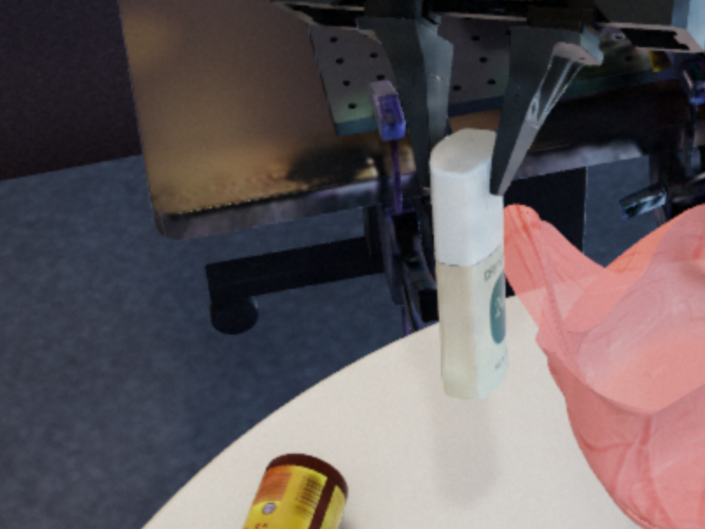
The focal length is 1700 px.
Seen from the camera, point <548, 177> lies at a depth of 132 cm.
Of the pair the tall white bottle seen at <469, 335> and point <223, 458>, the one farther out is point <223, 458>.
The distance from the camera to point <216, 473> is 101 cm.
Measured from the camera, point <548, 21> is 73 cm away.
